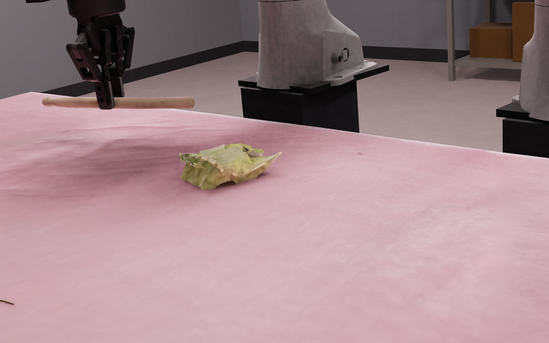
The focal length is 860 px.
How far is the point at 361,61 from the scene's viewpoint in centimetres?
149.6

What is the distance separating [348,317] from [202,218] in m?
0.267

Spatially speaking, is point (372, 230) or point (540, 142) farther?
point (540, 142)

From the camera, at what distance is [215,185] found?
3.083 feet

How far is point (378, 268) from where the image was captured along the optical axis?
70.1cm

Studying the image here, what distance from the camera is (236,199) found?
2.947ft

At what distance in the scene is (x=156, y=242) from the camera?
799 millimetres

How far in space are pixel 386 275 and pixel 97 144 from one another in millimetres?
598

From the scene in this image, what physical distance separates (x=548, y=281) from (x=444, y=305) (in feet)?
0.286

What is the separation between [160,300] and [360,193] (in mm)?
282

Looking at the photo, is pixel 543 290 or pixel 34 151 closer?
pixel 543 290

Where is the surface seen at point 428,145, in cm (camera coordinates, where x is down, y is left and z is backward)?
(-3.1, -18.4, -102.9)

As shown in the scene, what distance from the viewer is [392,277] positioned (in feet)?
2.240

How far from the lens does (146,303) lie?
2.216ft

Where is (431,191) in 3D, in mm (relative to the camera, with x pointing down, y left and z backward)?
(20, -160, -872)

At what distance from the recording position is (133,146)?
3.752 ft

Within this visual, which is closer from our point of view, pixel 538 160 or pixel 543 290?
pixel 543 290
